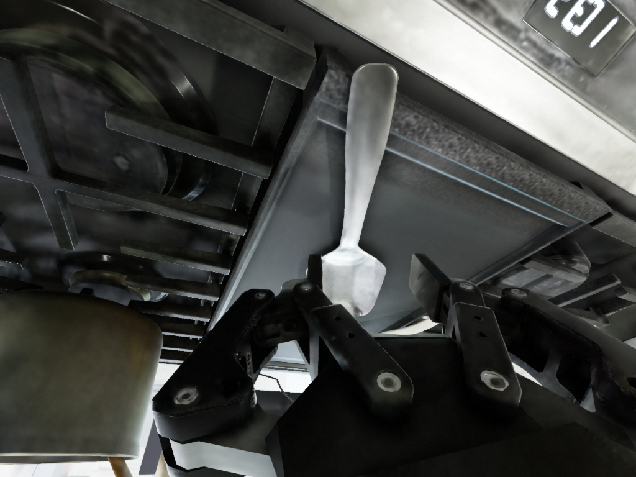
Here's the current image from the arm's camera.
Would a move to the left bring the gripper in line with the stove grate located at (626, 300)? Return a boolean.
False
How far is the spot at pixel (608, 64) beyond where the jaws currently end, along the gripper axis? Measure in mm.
Approximately 23 millimeters
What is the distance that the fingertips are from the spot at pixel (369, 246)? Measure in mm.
Approximately 77 millimeters
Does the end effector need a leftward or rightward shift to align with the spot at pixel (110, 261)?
Left
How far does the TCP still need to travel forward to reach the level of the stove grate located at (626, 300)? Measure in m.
Approximately 0.158 meters
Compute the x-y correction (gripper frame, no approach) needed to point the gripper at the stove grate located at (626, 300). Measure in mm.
374 millimeters right, then 124 millimeters down
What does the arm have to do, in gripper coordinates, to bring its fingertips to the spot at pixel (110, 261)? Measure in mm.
268 millimeters left, then 63 millimeters down, then 157 millimeters forward
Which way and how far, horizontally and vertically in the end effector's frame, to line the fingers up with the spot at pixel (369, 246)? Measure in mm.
18 millimeters right, then 15 millimeters down
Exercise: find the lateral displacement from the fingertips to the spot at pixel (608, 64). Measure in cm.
13.4 centimeters right
